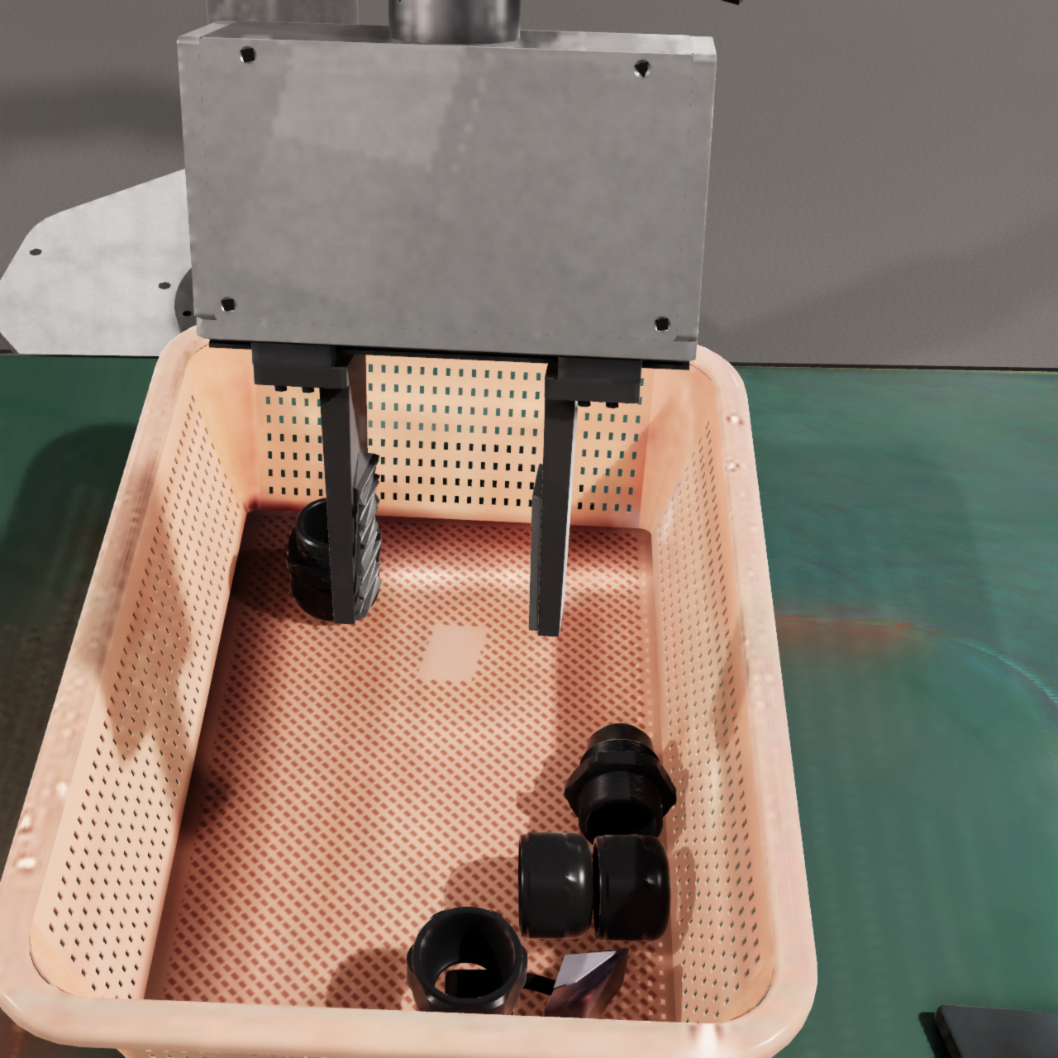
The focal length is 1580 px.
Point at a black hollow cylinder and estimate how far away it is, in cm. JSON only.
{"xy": [488, 941], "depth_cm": 56.5}
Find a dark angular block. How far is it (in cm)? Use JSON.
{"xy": [588, 981], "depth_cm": 55.6}
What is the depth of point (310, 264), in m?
0.44
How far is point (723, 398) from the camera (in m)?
0.69
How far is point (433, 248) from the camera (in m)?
0.43
